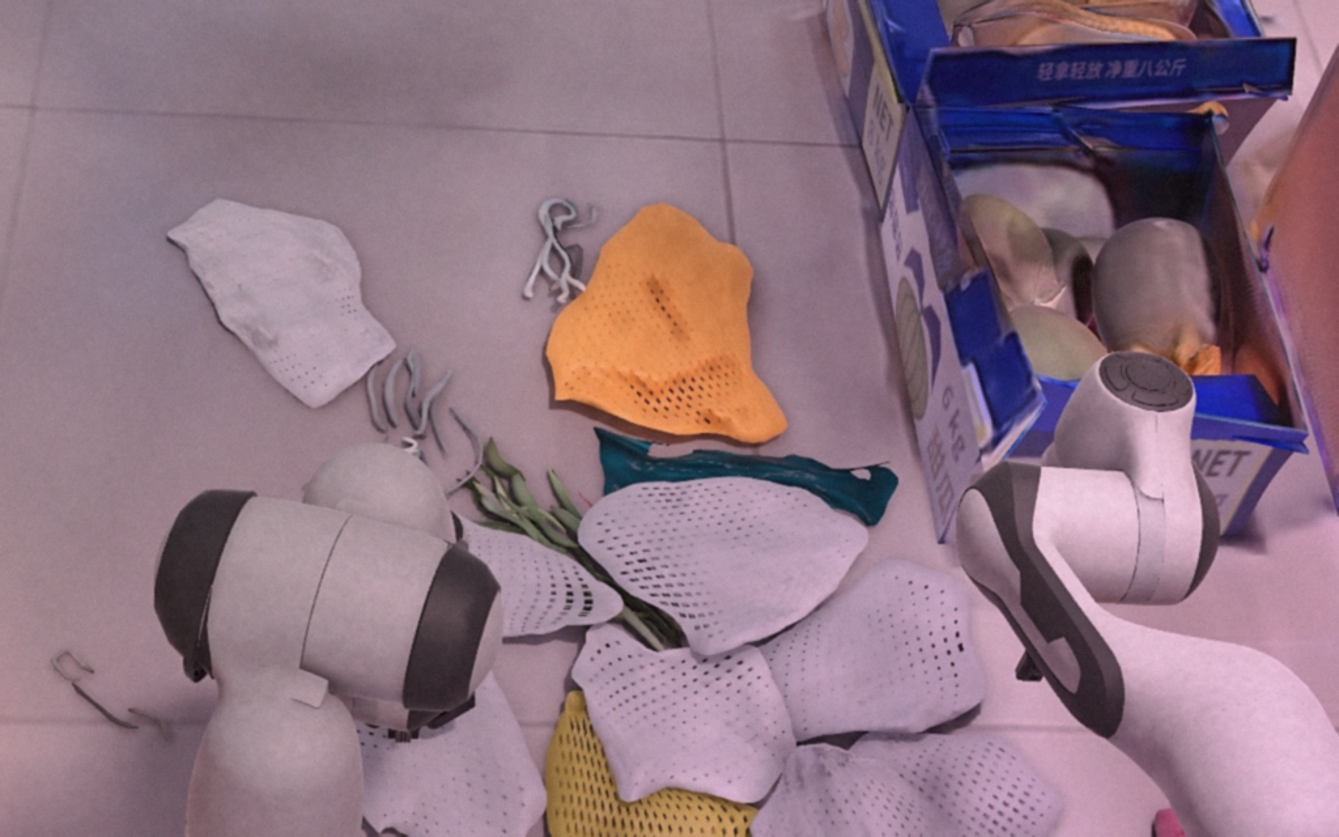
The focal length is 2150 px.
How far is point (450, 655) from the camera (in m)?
1.302
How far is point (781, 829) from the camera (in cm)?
196.3
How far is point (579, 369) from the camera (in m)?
2.272
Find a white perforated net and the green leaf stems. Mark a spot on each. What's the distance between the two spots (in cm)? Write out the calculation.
White perforated net: at (657, 747), depth ~ 200.3 cm
Green leaf stems: at (531, 527), depth ~ 216.3 cm
Offset in the image plane ~ 23.4 cm
Depth offset = 216.3 - 200.3 = 16.0 cm
Distance = sqrt(offset in the image plane**2 + depth offset**2) = sqrt(23.4**2 + 16.0**2) = 28.3 cm
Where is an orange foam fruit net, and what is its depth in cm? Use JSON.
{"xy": [706, 313], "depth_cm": 234.4}
